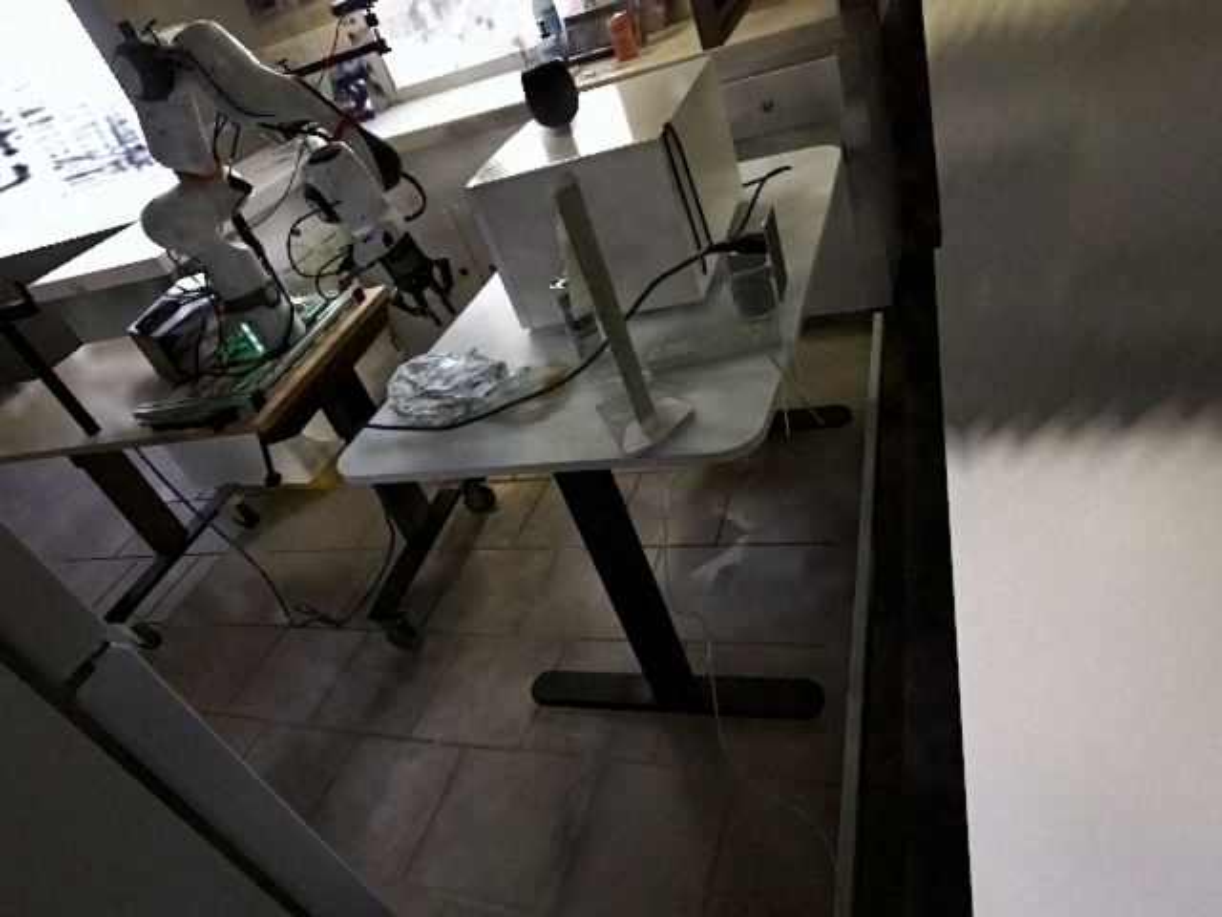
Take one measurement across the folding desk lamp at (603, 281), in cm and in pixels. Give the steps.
True span: about 39.2 cm
Opposite edges: (564, 174), (662, 442)
Span in the image = sqrt((662 - 564)^2 + (442 - 174)^2) = 285 px
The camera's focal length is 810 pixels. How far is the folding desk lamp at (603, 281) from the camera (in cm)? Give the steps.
Distance = focal length * true span / span in the image = 810 * 39.2 / 285 = 111.4 cm
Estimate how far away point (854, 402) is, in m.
2.383
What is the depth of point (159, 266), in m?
2.394
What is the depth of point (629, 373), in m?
1.143
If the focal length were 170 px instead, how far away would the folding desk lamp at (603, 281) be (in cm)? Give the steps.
Distance = focal length * true span / span in the image = 170 * 39.2 / 285 = 23.4 cm
